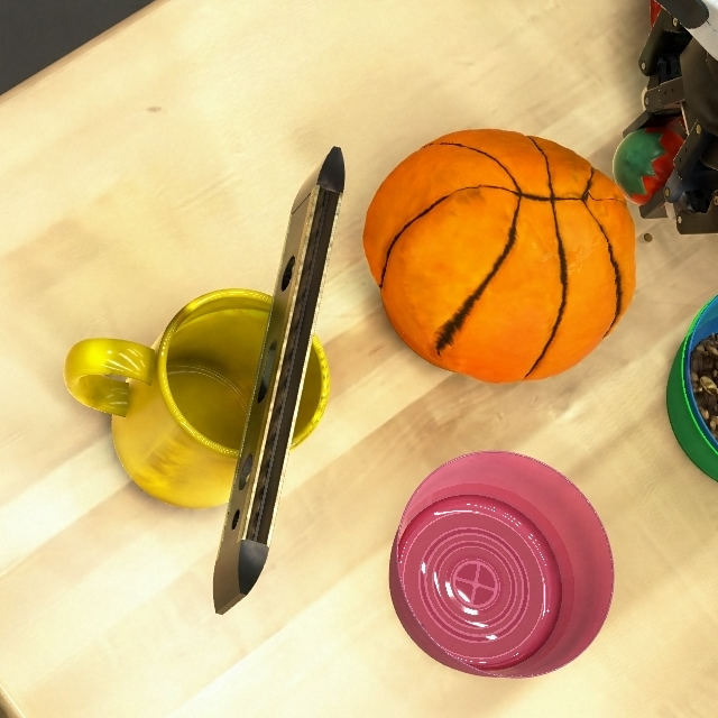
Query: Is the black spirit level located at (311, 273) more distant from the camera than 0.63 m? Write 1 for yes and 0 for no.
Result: 1
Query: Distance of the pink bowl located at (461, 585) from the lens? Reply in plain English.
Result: It's about 1.51 m away.
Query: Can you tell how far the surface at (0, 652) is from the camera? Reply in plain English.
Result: Approximately 1.42 m.
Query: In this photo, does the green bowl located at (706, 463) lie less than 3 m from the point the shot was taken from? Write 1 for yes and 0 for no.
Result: 1
